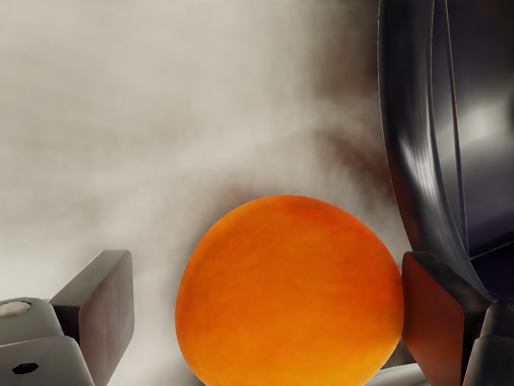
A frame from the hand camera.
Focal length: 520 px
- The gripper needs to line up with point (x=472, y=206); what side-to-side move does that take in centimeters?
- For point (x=472, y=206): 7.2 centimetres to the right.
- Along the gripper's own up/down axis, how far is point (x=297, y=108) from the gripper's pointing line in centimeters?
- Around 4.3 centimetres up, I think.
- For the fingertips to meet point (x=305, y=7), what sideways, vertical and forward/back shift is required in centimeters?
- To get to point (x=305, y=7): 1.1 centimetres to the right, 7.0 centimetres up and 2.4 centimetres forward.
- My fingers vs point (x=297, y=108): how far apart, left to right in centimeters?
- 0.9 centimetres to the right to line up with point (x=297, y=108).
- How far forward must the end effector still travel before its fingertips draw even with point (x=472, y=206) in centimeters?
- Approximately 4.9 centimetres.
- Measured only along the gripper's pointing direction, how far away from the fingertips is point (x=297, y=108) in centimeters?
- Roughly 2.5 centimetres ahead of the tips.
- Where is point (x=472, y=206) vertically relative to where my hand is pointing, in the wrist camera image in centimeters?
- Looks like 0.9 centimetres up.
